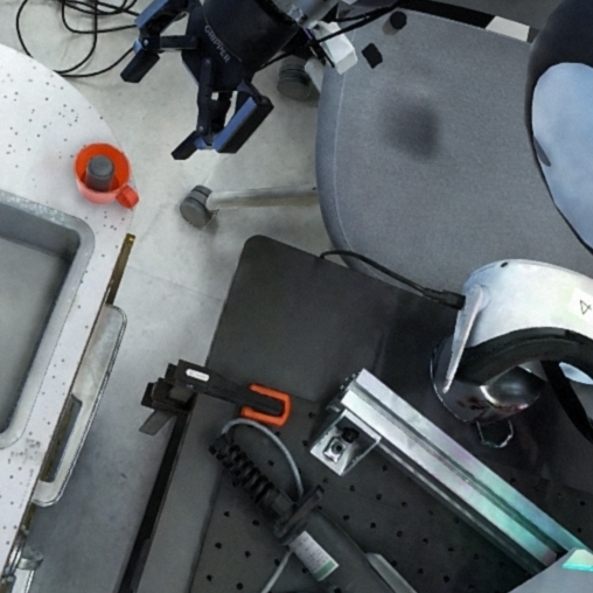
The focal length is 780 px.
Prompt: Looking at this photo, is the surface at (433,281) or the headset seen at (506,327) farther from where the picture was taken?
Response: The surface at (433,281)

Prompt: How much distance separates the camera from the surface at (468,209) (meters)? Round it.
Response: 1.09 m

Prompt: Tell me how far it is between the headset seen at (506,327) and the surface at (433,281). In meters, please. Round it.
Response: 0.46 m

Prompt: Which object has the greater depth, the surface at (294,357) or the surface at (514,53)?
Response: The surface at (514,53)

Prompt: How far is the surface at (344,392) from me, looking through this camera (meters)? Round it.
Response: 0.66 m

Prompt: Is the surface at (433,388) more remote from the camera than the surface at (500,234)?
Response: No

